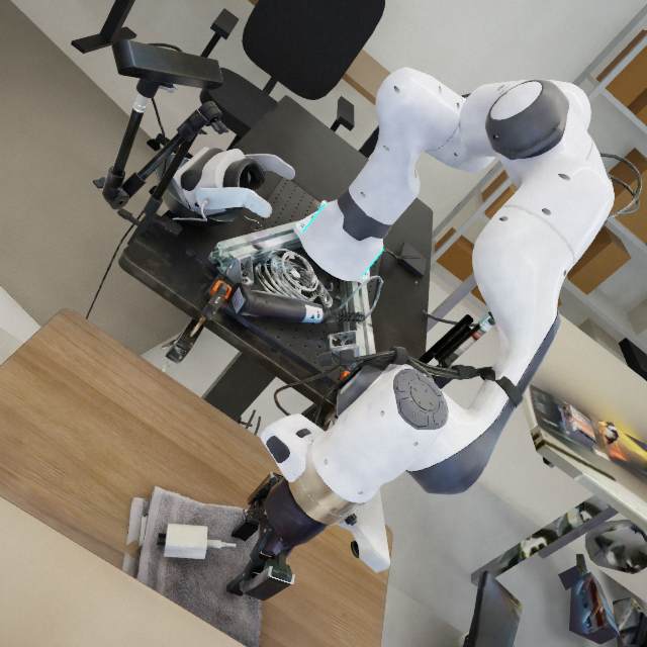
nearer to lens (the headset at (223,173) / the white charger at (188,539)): the white charger
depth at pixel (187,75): 83.1 cm
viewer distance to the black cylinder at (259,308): 105.2 cm
